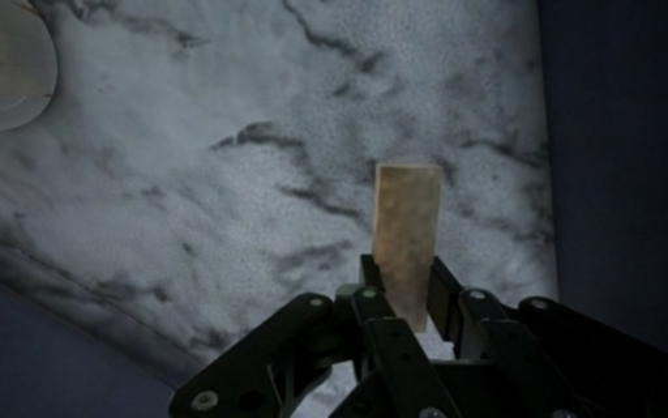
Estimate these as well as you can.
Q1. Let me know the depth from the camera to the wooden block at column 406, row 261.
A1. About 153 mm.

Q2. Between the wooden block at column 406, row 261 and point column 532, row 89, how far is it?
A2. Just about 140 mm.

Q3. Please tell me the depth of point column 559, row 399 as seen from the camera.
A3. About 72 mm from the camera.

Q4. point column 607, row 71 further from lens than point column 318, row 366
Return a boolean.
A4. True

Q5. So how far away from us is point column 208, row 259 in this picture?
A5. 237 mm from the camera.

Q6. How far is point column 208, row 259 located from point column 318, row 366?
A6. Close to 146 mm.

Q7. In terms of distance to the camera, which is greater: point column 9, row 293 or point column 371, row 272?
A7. I'd go with point column 9, row 293.

